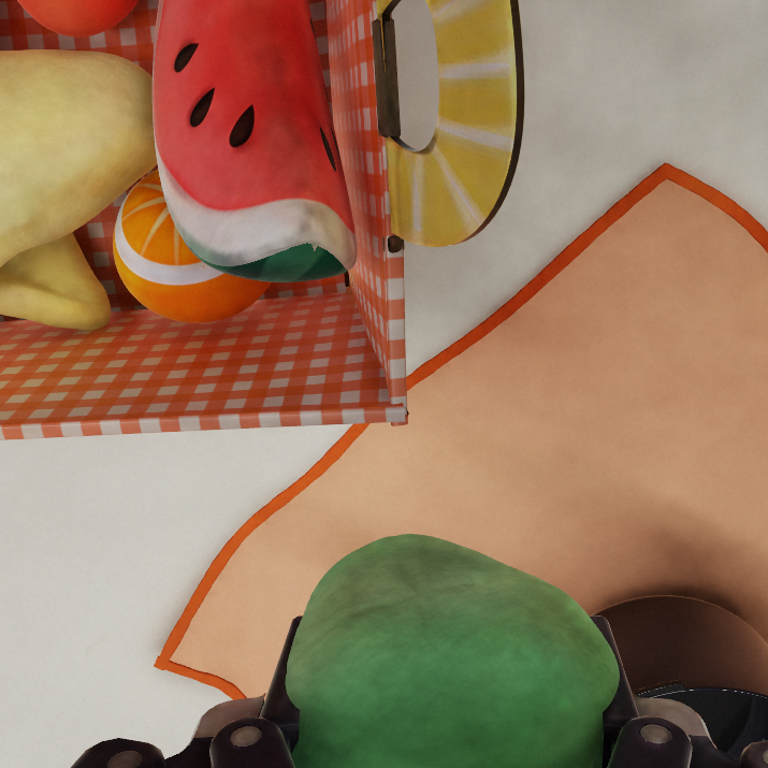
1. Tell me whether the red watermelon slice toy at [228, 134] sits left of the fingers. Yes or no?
yes
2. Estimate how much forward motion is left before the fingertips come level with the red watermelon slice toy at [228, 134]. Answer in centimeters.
6.2cm
